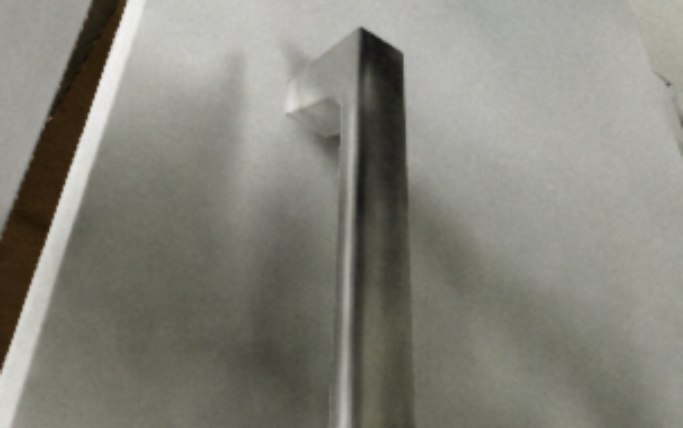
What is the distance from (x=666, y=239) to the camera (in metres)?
0.29

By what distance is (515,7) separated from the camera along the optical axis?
0.33 metres

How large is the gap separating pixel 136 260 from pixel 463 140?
4.53 inches

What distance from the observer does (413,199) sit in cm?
21.8

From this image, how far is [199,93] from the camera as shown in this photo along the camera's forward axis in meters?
0.20

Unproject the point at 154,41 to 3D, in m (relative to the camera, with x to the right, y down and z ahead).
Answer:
(-0.037, -0.034, 0.198)

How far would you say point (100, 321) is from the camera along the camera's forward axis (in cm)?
14.6

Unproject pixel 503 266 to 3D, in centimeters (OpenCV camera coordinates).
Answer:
(3.8, 1.2, 22.3)

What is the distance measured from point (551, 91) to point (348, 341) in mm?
191

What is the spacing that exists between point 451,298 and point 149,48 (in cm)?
8.0

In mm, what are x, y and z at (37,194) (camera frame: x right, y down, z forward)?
(-230, -14, 741)

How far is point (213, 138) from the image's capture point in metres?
0.19

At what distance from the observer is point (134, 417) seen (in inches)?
5.45

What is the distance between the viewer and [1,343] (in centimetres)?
67.5

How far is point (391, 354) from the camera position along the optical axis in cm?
13.5
